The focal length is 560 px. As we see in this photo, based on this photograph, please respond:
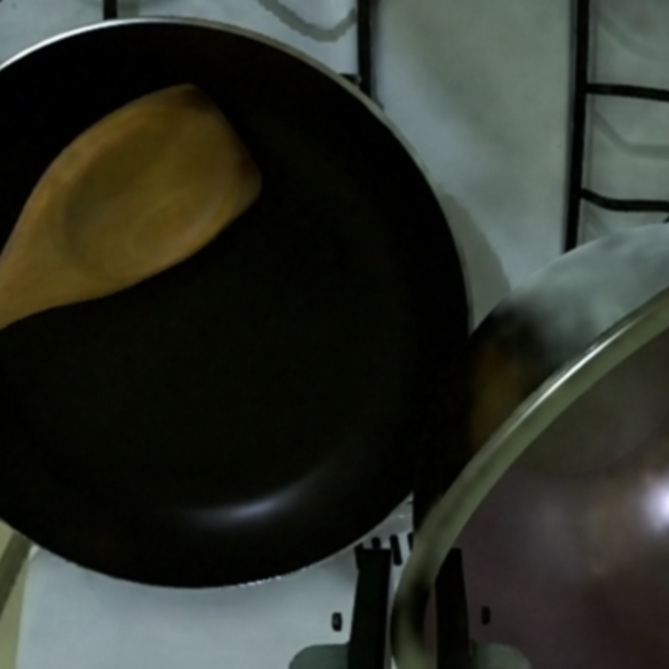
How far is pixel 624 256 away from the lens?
0.108 m

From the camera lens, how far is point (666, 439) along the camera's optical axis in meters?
0.199

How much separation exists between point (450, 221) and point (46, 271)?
163 millimetres

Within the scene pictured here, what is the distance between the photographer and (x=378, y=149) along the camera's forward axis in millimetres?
206

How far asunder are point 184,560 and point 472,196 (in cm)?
24.3

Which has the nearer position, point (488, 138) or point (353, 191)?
point (353, 191)

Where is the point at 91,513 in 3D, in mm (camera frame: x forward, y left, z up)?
(281, 136, -95)

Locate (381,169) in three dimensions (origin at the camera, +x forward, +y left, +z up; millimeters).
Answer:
(215, -17, 65)

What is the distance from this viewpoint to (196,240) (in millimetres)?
231

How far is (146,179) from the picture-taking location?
0.220 metres

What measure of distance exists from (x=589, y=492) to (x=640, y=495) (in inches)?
0.89

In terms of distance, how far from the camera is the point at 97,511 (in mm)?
283

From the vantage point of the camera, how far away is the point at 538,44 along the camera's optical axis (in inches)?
9.37

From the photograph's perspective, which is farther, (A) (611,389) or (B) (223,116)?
(B) (223,116)

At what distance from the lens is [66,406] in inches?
10.73

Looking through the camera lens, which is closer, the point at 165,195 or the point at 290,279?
the point at 165,195

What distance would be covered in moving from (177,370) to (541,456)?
0.561 ft
